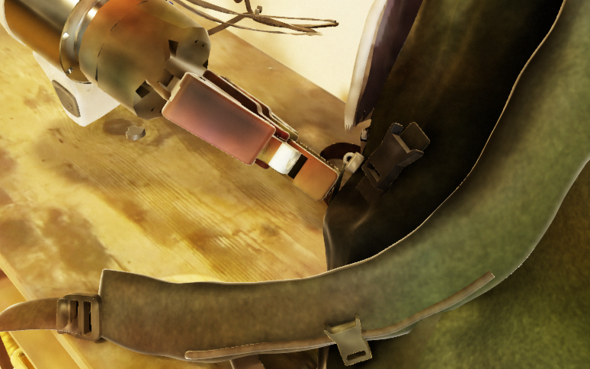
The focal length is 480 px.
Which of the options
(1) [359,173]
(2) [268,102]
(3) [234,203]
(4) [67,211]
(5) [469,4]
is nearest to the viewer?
(5) [469,4]

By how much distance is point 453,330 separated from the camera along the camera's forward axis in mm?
225

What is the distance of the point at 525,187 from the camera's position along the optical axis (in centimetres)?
20.5

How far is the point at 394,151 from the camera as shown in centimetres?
26.2

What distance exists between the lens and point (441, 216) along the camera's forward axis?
8.54 inches

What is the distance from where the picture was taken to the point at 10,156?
14.98 inches

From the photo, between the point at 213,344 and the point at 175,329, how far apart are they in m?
0.024

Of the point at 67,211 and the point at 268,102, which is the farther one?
the point at 268,102

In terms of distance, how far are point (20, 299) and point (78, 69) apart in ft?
1.375

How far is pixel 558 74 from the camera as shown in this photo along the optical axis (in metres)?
0.200

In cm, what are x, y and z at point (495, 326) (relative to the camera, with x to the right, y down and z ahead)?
(9.6, 6.8, 22.8)

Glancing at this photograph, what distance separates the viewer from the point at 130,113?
1.467 feet

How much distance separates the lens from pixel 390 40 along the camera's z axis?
13.61 inches

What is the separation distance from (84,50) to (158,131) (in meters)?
0.137

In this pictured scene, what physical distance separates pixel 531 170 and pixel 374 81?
159mm

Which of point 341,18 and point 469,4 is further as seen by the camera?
point 341,18

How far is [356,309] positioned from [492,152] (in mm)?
95

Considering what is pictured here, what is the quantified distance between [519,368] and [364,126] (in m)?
0.312

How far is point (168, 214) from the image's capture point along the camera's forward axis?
1.193 feet

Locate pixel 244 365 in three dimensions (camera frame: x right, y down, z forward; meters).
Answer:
(-0.028, 0.100, 0.271)

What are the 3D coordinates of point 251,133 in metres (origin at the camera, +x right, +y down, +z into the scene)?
(-0.024, -0.029, 0.274)

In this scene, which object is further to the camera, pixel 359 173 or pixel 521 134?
pixel 359 173

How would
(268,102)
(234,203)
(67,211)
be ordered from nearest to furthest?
(67,211), (234,203), (268,102)
